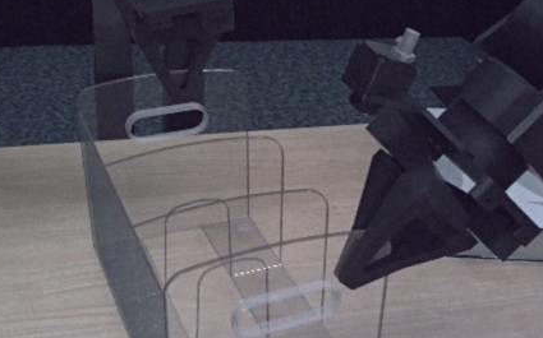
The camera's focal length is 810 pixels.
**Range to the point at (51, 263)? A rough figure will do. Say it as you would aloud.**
sixty-eight centimetres

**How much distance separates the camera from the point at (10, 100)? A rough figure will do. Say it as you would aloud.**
two hundred eighteen centimetres

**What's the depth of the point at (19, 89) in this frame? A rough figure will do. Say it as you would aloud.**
two hundred twenty-three centimetres

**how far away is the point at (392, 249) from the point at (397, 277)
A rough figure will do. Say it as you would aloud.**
twenty-two centimetres

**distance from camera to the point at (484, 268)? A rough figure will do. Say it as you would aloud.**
seventy-one centimetres

